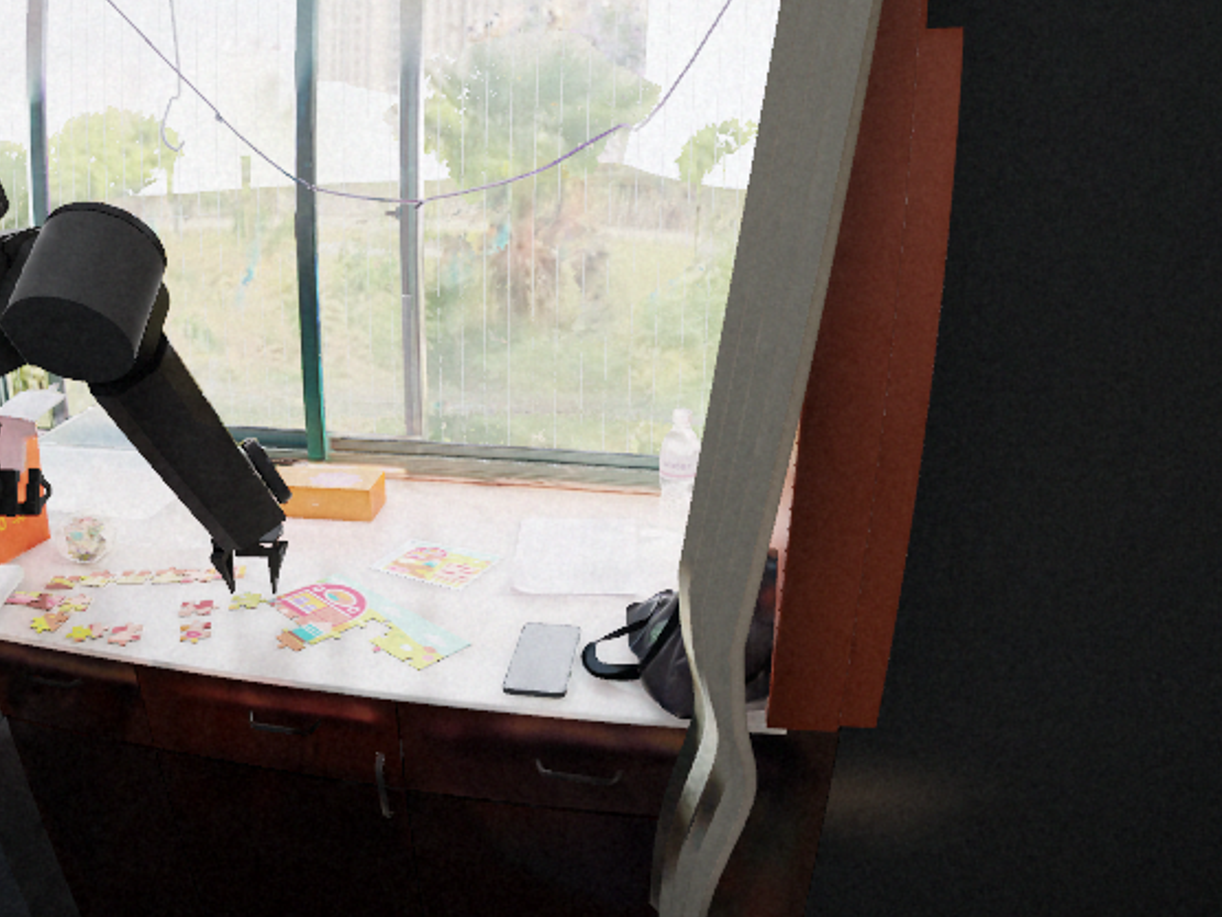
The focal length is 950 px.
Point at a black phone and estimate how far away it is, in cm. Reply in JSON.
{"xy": [541, 665], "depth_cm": 123.7}
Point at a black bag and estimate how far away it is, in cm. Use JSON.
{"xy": [660, 623], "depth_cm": 125.7}
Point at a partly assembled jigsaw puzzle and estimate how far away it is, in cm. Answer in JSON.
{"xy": [313, 601], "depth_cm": 137.2}
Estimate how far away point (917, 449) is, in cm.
100.9
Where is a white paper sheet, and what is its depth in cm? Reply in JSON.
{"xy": [563, 555], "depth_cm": 157.3}
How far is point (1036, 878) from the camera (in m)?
1.24
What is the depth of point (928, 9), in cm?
83.7
